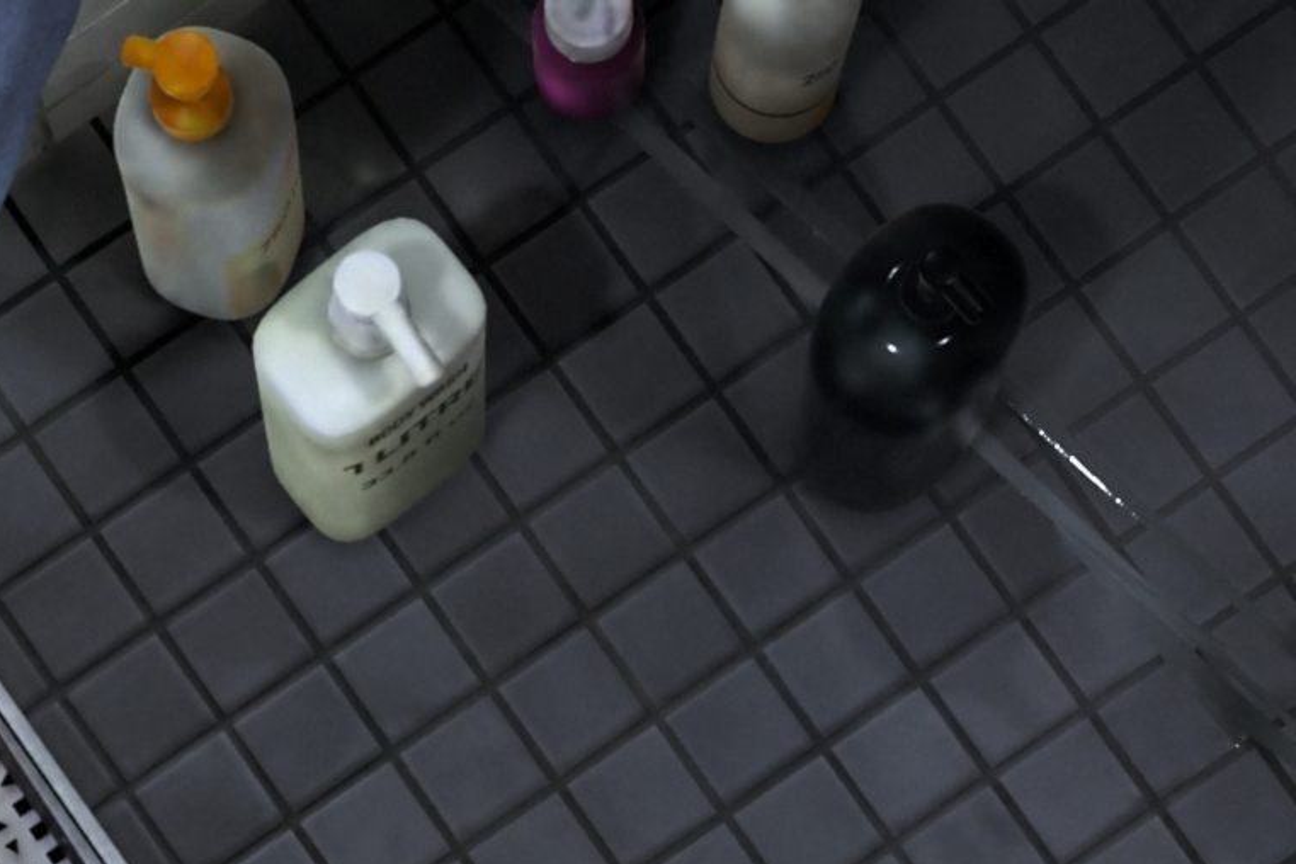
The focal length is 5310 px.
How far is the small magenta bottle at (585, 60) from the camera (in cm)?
226.9
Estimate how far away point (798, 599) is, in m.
2.26
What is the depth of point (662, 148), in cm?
229.3
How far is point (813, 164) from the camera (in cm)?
229.3
